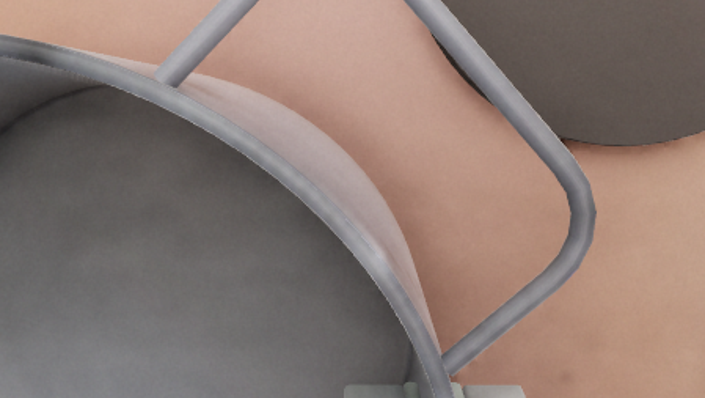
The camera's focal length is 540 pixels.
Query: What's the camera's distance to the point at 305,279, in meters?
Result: It's roughly 0.118 meters from the lens.
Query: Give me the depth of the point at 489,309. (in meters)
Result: I'd say 0.129 meters.
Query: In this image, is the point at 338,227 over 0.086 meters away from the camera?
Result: No.
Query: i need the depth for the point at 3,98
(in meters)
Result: Depth: 0.099 meters.
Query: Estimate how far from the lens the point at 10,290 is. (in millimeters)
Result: Close to 121 millimeters.
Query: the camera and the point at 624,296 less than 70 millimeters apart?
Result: No.
